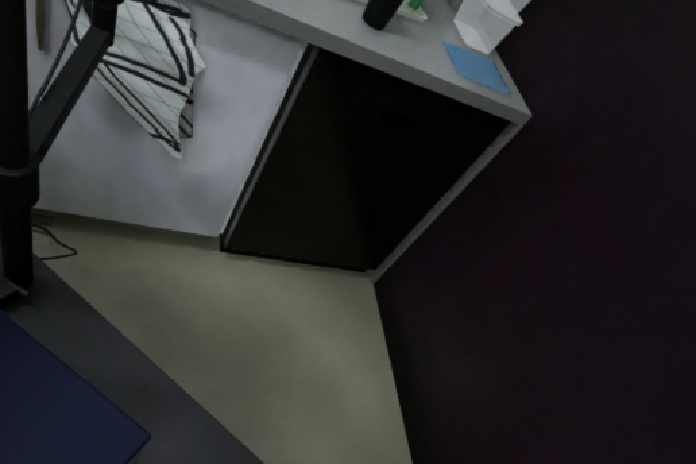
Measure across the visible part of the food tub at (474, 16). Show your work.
Actual size ≈ 16.9 cm
Edge pixels: (462, 2), (502, 38)
Size in the image = √((502 − 462)² + (38 − 2)²) = 54 px
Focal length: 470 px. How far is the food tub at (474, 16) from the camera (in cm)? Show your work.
Depth = focal length × actual size / size in the image = 470 × 16.9 / 54 = 147.1 cm
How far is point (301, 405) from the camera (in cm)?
152.3
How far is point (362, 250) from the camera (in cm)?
178.2
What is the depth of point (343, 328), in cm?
177.7
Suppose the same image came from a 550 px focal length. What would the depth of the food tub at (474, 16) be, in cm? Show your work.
Depth = focal length × actual size / size in the image = 550 × 16.9 / 54 = 172.1 cm
